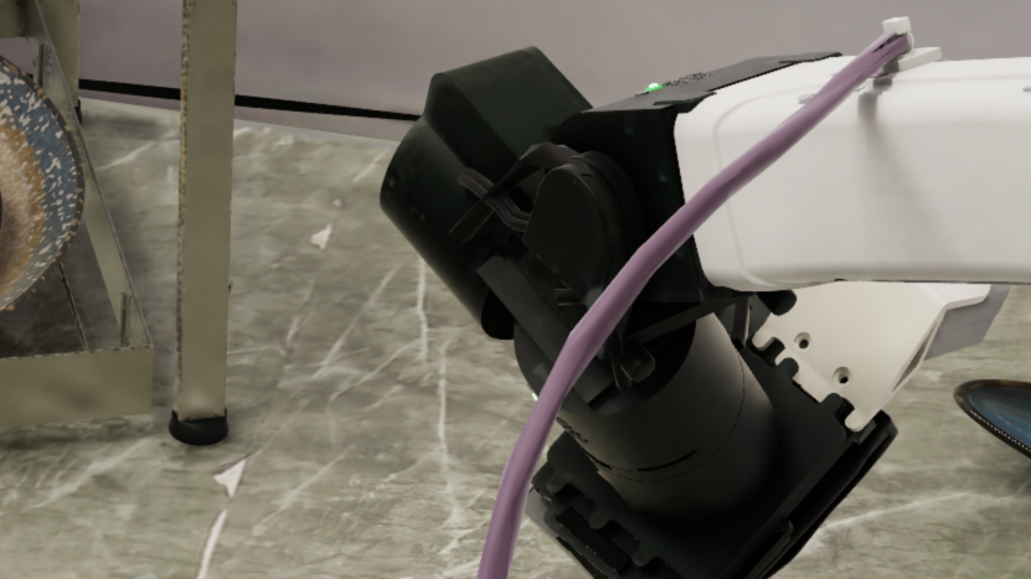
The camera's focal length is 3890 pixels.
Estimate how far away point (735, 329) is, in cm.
121.7
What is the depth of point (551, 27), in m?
1.807
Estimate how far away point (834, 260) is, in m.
1.049
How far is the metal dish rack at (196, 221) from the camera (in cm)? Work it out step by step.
Real size: about 2.1 cm
Opposite edges: (177, 222), (230, 223)
Size in the image = sqrt((230 - 177)^2 + (223 - 222)^2) = 53 px
Distance = focal length * real size / size in the image = 3890 * 2.1 / 53 = 154.1 cm
